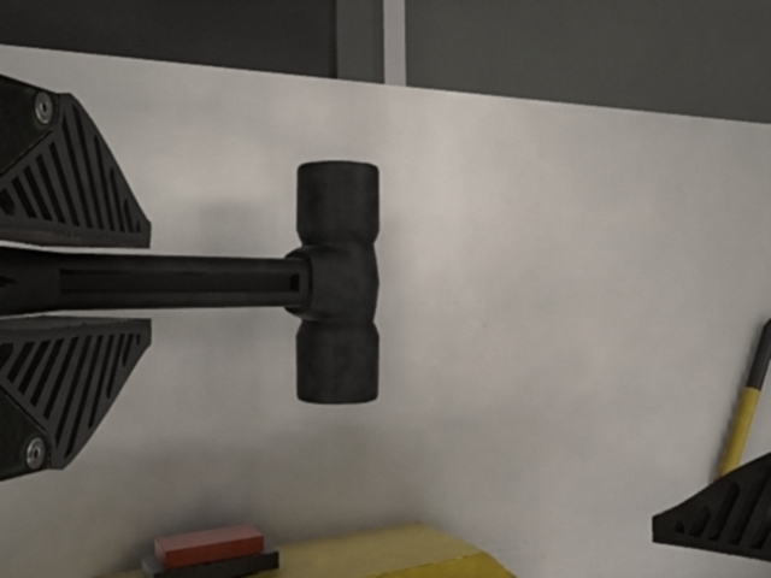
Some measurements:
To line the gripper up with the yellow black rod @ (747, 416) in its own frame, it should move 19.8 centimetres right and 5.7 centimetres down.
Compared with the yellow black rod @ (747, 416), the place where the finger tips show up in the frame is higher.
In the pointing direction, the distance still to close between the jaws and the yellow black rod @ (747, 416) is 21.6 centimetres.
